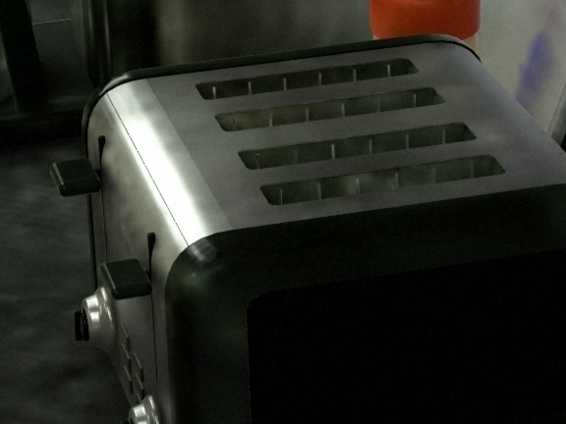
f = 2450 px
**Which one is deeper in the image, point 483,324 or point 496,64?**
point 496,64

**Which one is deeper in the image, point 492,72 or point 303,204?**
point 492,72

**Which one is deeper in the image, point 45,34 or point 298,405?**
point 45,34

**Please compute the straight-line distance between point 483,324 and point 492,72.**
roughly 50 cm

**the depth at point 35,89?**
roughly 184 cm

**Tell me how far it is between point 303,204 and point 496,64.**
roughly 50 cm

